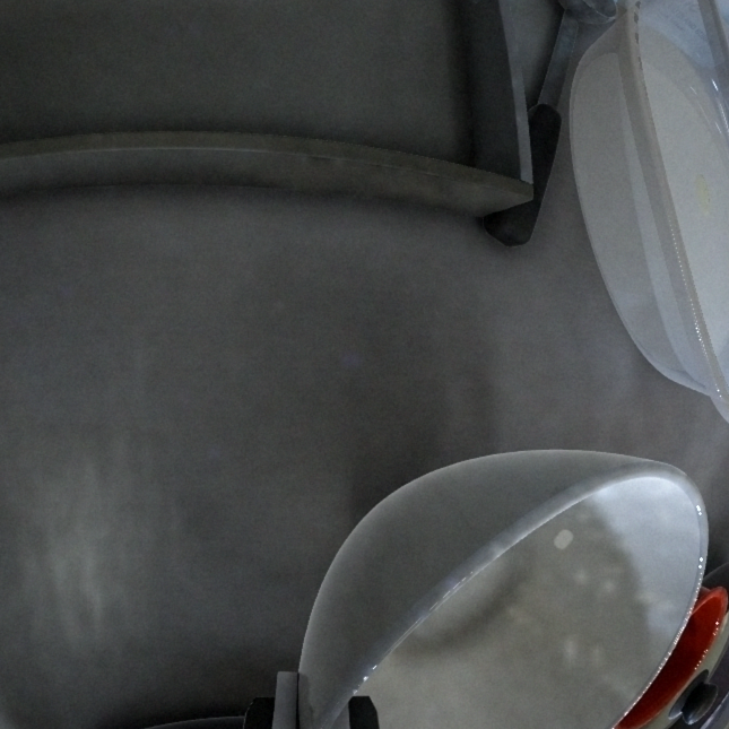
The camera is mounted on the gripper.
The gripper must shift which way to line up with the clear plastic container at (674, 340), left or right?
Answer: Right
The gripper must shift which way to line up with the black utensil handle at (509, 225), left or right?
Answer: Right
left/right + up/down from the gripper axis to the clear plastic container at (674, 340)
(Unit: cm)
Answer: Right by 15.9 centimeters, up by 8.8 centimeters
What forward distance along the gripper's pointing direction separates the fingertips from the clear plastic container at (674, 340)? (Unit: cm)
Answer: 6.9 centimeters
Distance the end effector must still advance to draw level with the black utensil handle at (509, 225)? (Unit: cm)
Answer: 7.7 centimeters
